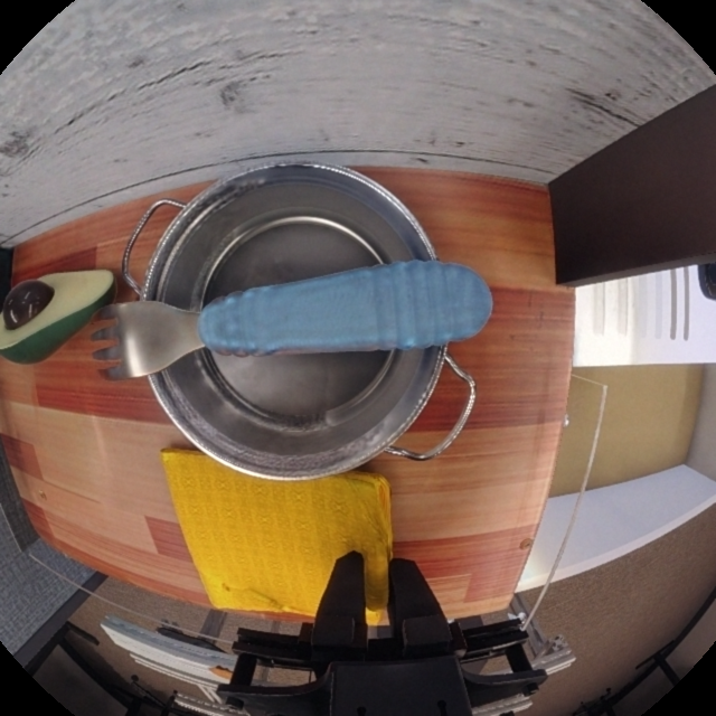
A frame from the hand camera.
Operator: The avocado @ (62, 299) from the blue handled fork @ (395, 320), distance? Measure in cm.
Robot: Around 14.5 centimetres, point to point.
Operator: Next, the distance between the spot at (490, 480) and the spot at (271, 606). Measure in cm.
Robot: 13.8 centimetres
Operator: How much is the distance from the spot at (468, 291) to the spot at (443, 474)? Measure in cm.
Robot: Approximately 8.7 centimetres.
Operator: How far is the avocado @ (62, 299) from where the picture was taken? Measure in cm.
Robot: Depth: 9.6 centimetres.
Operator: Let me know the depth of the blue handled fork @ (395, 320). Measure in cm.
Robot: Around 7.8 centimetres.
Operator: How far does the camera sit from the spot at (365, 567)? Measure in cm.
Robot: Estimated at 10.8 centimetres.
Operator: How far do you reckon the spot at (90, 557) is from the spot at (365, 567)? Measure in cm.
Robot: Estimated: 21.9 centimetres.
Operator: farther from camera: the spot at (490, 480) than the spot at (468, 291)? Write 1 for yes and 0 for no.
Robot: 1
